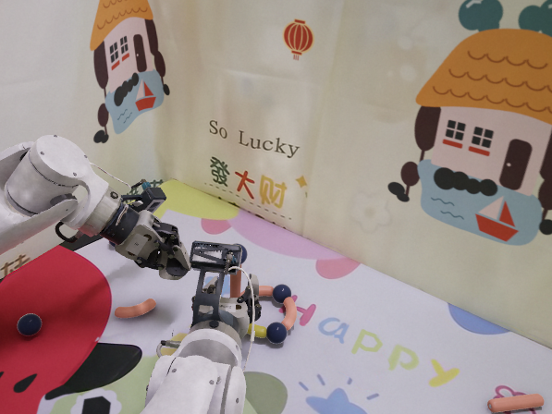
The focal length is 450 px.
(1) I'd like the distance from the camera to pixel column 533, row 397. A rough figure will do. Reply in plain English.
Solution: About 27 inches.
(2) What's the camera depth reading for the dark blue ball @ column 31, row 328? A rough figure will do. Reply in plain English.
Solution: About 28 inches.
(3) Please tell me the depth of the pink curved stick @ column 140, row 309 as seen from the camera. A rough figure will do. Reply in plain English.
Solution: Roughly 31 inches.
